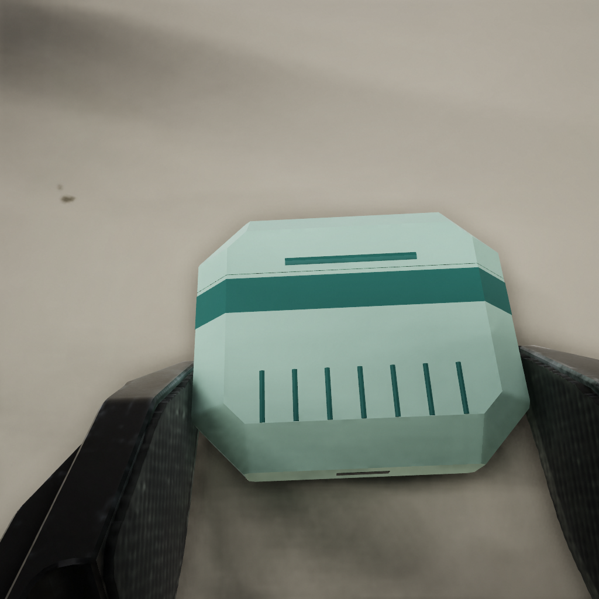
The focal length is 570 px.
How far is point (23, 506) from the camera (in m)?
0.068
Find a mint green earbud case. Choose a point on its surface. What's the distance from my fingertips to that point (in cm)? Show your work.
Where the fingertips would meet: pixel (350, 365), depth ≈ 10.6 cm
Mint green earbud case: pixel (378, 329), depth ≈ 9.0 cm
Ahead = object depth − fingertip depth = 9.0 − 10.6 = -1.6 cm
Right of the fingertips ≈ 0.3 cm
Down from the fingertips ≈ -0.8 cm
Distance = √(ahead² + right² + down²) = √((-1.6)² + 0.3² + (-0.8)²) = 1.8 cm
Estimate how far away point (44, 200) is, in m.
0.132
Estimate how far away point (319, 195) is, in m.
0.131
